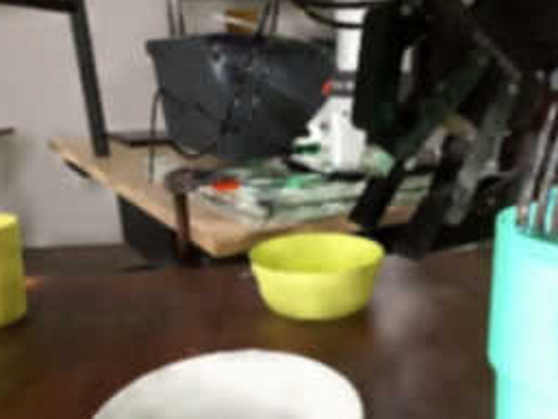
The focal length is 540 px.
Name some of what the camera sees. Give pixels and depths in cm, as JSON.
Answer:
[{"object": "yellow green bowl", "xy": [315, 278], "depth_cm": 42.8}, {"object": "white dish", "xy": [203, 415], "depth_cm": 31.5}]

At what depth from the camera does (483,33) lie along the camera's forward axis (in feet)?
0.930

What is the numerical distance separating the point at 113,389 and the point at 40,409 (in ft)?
0.146

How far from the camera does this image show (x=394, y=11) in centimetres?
26.3

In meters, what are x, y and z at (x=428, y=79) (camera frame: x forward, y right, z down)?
(0.283, 0.079, -0.064)

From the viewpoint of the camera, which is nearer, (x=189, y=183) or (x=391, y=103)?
(x=391, y=103)

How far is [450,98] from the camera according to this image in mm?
273

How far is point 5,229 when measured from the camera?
468 mm

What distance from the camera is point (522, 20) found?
0.274 meters

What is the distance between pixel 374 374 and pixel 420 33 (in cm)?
21.7

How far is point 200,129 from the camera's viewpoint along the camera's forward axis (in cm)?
107.8

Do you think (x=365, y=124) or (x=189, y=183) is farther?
(x=189, y=183)

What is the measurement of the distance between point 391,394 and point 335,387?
0.062 meters

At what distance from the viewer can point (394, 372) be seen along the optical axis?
1.184 feet

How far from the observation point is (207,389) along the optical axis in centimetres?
32.3

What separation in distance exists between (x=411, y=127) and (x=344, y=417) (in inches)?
5.98

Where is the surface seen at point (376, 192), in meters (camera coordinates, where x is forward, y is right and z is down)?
(0.278, 0.052, -0.007)
